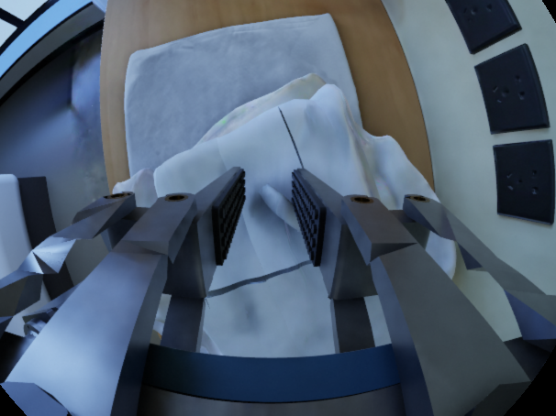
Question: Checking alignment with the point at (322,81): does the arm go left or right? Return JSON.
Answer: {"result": "right"}

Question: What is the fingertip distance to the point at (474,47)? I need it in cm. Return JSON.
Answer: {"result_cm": 30.0}

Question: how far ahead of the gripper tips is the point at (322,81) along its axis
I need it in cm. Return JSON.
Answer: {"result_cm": 16.1}

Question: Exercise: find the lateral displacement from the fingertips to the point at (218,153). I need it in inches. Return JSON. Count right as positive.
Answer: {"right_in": -1.3}

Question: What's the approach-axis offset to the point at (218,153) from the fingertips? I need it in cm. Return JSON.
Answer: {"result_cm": 1.6}

